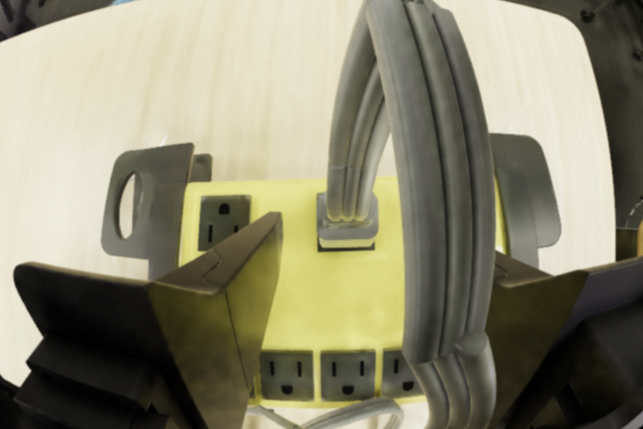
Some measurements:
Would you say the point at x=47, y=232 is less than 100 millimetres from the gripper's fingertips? nope
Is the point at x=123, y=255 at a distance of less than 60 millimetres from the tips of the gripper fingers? nope
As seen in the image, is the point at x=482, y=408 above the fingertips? nope
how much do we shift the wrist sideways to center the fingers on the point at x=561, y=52 right 186 millimetres
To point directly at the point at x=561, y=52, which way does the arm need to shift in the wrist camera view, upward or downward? up
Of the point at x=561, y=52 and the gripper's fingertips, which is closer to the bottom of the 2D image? the gripper's fingertips
